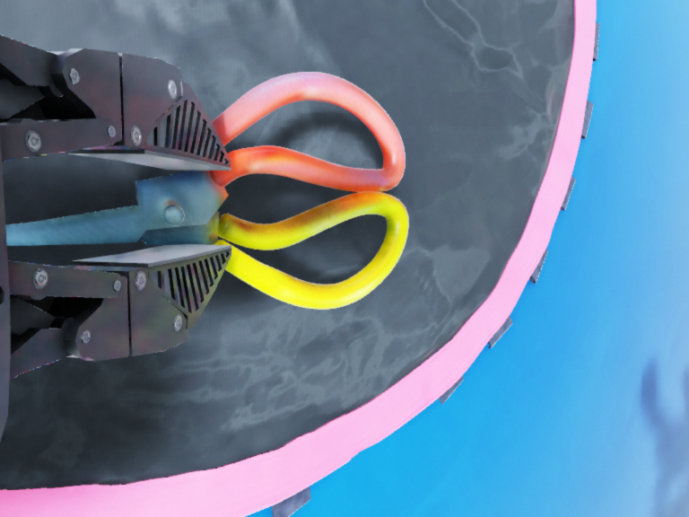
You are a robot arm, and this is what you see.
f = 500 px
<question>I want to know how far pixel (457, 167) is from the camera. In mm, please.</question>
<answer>391mm or so.</answer>
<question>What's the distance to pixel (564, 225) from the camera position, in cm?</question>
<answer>Depth: 50.2cm.</answer>
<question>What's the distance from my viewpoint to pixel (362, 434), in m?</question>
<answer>Somewhere near 0.369m.</answer>
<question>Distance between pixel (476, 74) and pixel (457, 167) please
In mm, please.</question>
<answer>About 82mm, straight-line.</answer>
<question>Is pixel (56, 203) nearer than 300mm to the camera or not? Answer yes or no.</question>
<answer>yes</answer>
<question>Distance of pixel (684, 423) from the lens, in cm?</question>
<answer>74.4cm from the camera.</answer>
